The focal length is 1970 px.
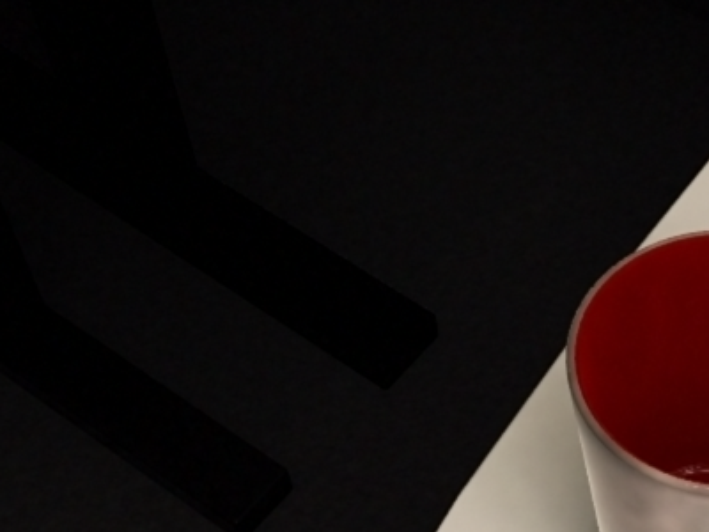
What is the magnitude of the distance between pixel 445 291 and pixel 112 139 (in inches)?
11.47

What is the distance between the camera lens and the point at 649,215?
5.326ft

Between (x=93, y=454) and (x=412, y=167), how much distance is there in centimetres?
36.9

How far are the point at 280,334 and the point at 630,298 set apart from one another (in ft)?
3.389

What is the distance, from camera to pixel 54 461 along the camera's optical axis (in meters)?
1.542

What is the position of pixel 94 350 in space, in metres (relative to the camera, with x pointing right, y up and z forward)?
(-0.202, -0.066, 1.557)

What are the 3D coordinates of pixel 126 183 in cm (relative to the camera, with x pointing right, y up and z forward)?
(-18.3, 6.6, 160.9)

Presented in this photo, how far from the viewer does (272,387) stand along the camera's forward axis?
156.2 cm

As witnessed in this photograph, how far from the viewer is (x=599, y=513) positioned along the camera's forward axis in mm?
579

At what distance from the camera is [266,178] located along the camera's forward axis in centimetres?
169.4

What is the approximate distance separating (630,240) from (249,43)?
411 mm

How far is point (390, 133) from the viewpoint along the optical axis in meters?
1.709

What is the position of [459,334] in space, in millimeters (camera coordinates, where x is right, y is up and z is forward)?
(84, -55, 1572)

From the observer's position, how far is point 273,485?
146.5 cm

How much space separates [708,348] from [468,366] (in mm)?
955

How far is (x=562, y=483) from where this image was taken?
2.127 ft

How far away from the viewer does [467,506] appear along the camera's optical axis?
64.7 cm
